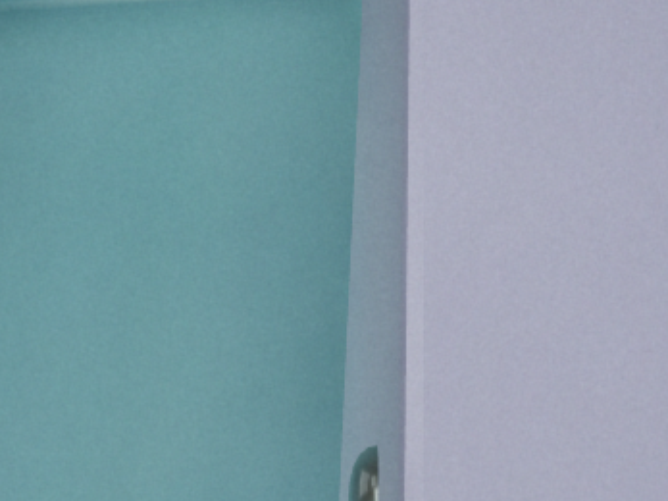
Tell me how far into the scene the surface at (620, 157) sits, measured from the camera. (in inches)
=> 4.4 inches
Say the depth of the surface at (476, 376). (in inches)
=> 3.9 inches
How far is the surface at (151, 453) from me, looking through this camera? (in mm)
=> 367 millimeters
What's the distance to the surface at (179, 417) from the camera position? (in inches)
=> 14.6 inches
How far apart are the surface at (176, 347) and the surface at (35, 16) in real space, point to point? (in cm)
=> 11.0 centimeters
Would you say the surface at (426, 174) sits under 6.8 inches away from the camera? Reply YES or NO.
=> YES
